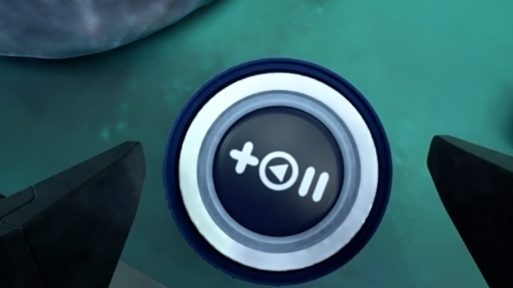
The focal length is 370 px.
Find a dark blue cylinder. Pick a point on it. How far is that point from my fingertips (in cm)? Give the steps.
Where the fingertips would meet: pixel (287, 154), depth ≈ 11.3 cm
Dark blue cylinder: pixel (317, 165), depth ≈ 13.4 cm
Ahead = object depth − fingertip depth = 13.4 − 11.3 = 2.1 cm
Right of the fingertips ≈ 1.2 cm
Down from the fingertips ≈ 0.4 cm
Distance = √(ahead² + right² + down²) = √(2.1² + 1.2² + 0.4²) = 2.5 cm
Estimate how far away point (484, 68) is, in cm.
23.4
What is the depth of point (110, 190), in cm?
8.8
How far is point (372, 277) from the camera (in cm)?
23.1
